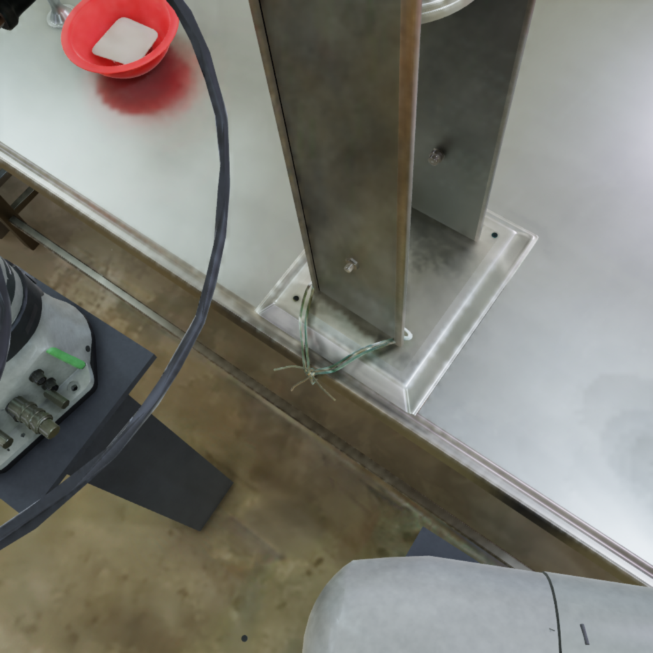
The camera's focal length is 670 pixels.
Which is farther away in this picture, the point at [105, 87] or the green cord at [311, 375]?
The point at [105, 87].
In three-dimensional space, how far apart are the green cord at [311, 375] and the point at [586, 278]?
36.0 centimetres.
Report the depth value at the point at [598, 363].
79.0 centimetres.
